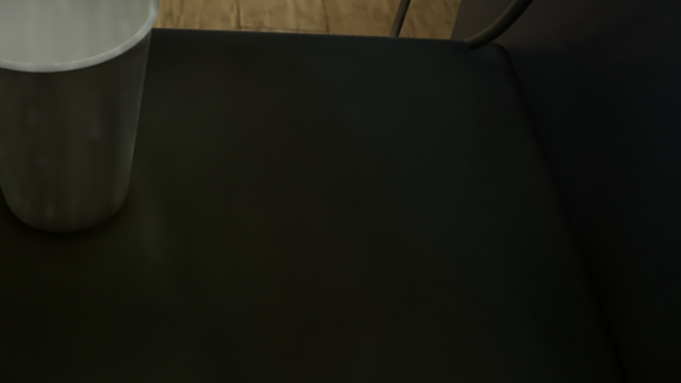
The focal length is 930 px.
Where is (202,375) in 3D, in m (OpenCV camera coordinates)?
(-0.059, 0.079, 0.401)

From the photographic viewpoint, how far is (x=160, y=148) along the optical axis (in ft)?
1.600

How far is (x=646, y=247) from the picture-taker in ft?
1.419

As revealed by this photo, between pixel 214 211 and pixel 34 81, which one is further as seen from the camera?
pixel 214 211

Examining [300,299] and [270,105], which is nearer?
[300,299]

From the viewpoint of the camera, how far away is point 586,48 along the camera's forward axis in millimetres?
497

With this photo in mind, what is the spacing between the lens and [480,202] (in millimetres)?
501

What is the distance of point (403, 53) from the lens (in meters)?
0.585

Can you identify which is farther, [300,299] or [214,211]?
[214,211]

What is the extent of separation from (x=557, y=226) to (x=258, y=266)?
0.169 metres

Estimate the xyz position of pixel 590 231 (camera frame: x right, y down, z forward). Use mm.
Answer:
(132, 21, 490)

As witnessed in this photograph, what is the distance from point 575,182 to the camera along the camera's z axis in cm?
50.8

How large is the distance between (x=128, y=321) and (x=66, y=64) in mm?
123

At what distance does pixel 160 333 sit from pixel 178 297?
0.82 inches

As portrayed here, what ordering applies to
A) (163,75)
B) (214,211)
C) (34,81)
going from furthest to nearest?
(163,75), (214,211), (34,81)

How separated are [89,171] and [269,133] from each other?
124 millimetres

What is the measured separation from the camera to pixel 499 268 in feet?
1.545

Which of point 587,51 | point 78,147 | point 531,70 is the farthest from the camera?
point 531,70

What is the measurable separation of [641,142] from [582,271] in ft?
0.273

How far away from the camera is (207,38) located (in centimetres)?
56.6

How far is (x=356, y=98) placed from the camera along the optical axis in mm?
541

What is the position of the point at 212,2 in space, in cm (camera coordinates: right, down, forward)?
(-19.8, -29.3, 144.7)

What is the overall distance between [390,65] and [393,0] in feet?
3.207
